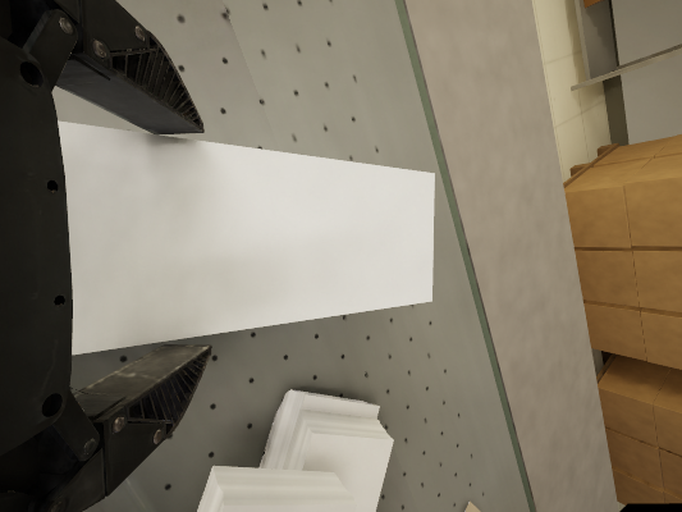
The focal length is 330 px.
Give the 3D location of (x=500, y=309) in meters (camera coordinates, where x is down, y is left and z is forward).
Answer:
(0.086, -0.259, 0.554)

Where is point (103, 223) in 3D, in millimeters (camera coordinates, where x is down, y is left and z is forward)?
(-15, 108, 143)

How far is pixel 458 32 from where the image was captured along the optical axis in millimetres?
468

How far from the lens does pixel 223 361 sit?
0.300m

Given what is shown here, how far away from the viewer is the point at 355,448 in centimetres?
31.2

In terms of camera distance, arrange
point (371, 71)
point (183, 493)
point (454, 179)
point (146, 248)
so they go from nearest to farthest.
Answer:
point (146, 248)
point (183, 493)
point (371, 71)
point (454, 179)

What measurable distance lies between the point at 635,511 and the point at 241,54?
36.1 centimetres

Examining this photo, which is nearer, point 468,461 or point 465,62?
point 465,62

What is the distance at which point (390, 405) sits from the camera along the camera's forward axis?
0.422 meters

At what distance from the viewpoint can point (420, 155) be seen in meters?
0.434

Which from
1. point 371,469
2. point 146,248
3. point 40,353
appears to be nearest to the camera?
point 40,353

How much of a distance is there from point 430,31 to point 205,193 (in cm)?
41.9

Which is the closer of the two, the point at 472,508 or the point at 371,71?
the point at 371,71

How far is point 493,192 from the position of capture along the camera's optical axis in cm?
52.9

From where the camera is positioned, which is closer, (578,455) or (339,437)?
(339,437)

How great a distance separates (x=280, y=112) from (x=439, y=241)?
26.8 centimetres

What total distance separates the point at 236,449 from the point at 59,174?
1.047 feet

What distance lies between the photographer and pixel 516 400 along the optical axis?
591mm

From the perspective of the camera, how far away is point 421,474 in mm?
460

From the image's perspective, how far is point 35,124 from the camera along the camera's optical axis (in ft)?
0.203

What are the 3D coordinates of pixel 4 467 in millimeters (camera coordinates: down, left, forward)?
(52, 83, 76)

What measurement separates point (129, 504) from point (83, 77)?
1.053ft

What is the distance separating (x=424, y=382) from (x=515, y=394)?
23.9 centimetres
